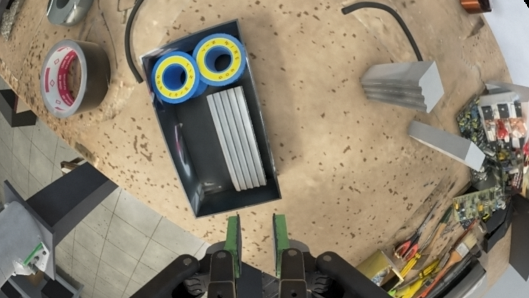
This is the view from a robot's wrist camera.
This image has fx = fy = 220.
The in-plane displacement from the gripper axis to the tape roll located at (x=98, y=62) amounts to 7.4 inches to the left and 5.6 inches up.
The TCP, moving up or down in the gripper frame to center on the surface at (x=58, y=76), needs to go 5.6 inches up.
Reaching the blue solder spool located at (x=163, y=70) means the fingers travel 3.5 inches to the left, 4.6 inches up and 2.9 inches forward.
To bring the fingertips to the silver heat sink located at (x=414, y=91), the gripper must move 5.0 inches to the right, 4.1 inches up and 0.9 inches forward.
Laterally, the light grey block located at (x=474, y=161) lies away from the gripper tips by 9.1 inches to the right.
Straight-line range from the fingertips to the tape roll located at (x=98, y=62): 10.1 inches.
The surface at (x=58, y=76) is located 12.8 inches from the end effector's fingertips.
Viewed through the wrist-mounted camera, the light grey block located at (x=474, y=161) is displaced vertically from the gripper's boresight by 1.9 inches up.
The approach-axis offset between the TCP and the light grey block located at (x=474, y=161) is 0.5 inches.
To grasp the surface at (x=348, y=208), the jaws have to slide right.
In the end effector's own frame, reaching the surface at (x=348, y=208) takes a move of 5.2 inches to the right, 2.6 inches down and 4.8 inches forward.
